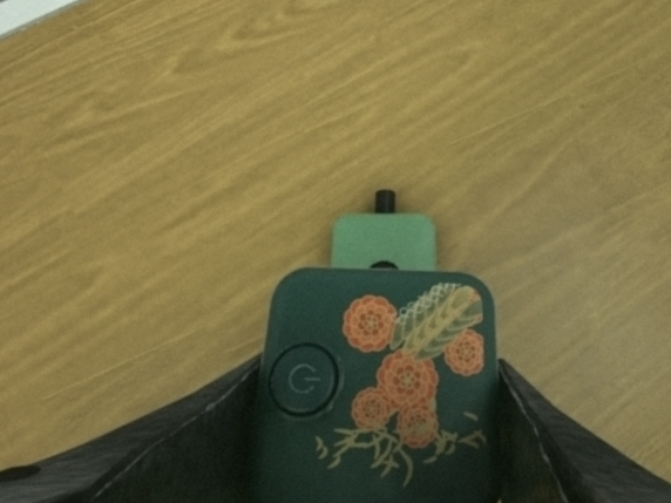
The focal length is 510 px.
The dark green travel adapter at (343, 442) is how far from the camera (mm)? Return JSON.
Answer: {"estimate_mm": 120}
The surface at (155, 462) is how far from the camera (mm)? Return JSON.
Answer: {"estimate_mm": 87}
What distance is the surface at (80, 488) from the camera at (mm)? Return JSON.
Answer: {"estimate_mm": 74}
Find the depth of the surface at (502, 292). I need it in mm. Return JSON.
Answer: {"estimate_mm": 237}
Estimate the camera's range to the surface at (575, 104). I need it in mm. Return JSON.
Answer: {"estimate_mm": 247}
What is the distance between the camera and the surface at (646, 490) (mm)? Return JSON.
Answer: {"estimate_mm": 69}
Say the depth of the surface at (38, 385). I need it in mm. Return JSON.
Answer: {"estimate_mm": 258}
